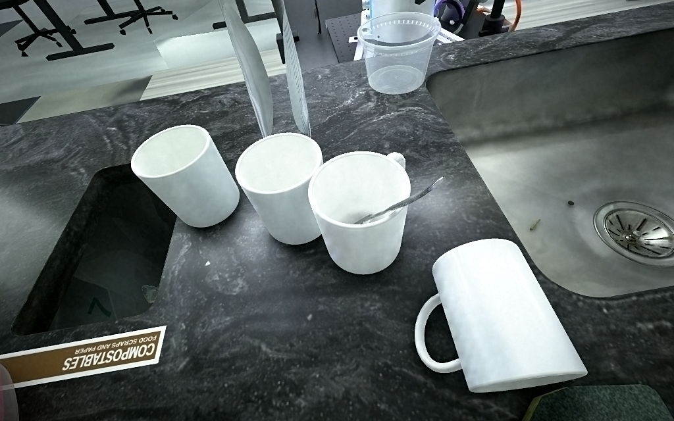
Find the depth of the white mug seen at (499, 311).
180mm
What's the range from the camera to the clear plastic tub seen at (399, 72)?
416mm
how far away is the sink drain strainer seen at (655, 241) from the metal spoon seen at (422, 193)
512mm
the metal spoon seen at (422, 193) or the sink drain strainer seen at (655, 241) nearer to camera
The metal spoon
